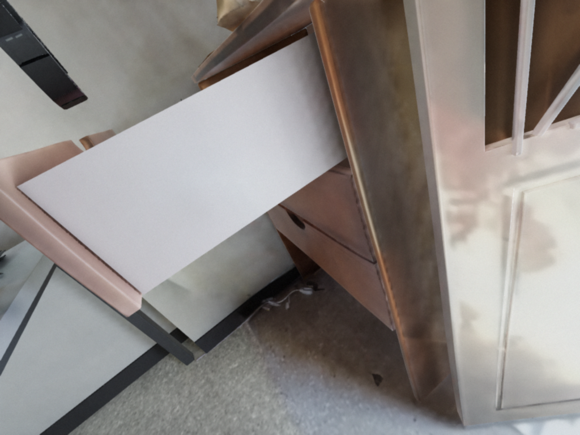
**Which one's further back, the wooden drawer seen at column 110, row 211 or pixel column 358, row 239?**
The farther one is pixel column 358, row 239.

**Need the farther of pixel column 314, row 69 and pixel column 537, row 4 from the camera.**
I'd go with pixel column 314, row 69.

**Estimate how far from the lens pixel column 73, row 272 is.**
Pixel column 73, row 272 sits about 19.6 centimetres away.

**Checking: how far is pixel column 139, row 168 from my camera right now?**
Somewhere near 20.4 centimetres.

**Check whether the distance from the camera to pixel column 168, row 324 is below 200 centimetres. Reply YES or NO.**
YES

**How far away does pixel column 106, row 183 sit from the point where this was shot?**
Roughly 19.8 centimetres from the viewpoint.

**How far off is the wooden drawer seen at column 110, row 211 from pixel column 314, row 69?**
roughly 21.5 centimetres

